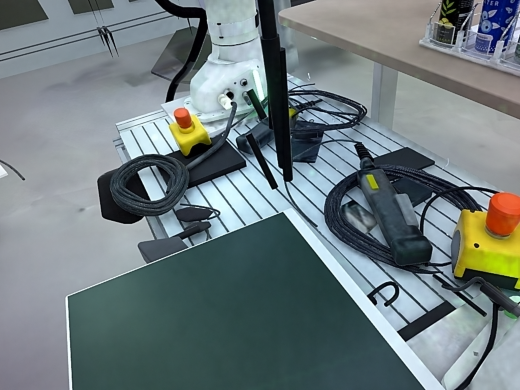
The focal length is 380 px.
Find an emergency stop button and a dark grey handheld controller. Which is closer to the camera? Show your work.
Emergency stop button: at (187, 143), depth ~ 75.5 cm
Dark grey handheld controller: at (404, 221), depth ~ 53.1 cm
Comparison: 53.1 < 75.5
Answer: dark grey handheld controller
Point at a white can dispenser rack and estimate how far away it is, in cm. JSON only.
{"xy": [435, 40], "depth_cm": 71.8}
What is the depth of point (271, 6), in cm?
45.1
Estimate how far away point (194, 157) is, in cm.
78.2
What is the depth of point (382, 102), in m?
1.232
